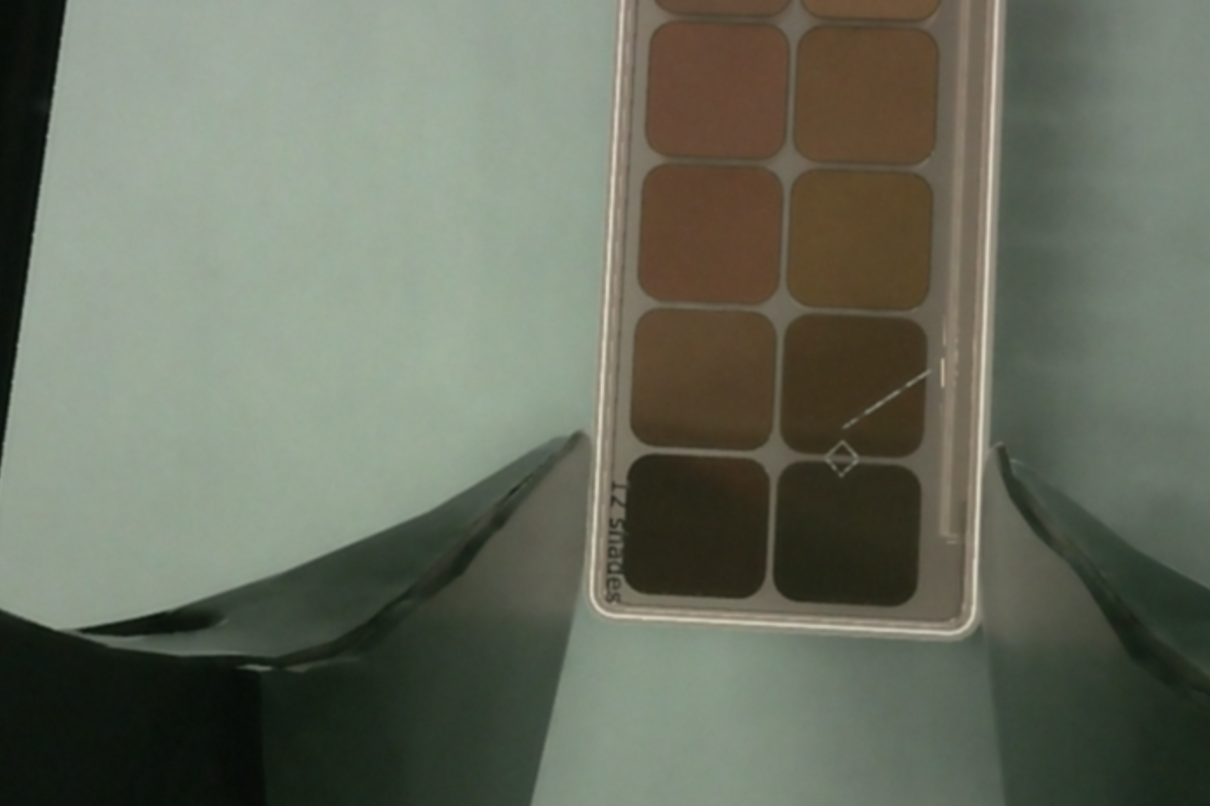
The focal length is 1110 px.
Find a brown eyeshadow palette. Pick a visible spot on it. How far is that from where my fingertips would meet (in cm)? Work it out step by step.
Where the fingertips would meet: pixel (788, 443), depth ≈ 14.2 cm
Brown eyeshadow palette: pixel (728, 450), depth ≈ 14.6 cm
Forward = object depth − fingertip depth = 14.6 − 14.2 = 0.4 cm
Right of the fingertips ≈ -0.8 cm
Down from the fingertips ≈ 0.1 cm
Straight-line distance = √(forward² + right² + down²) = √(0.4² + (-0.8)² + 0.1²) = 0.9 cm
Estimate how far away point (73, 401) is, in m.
0.177
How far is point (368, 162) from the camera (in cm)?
17.9
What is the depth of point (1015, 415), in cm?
17.7
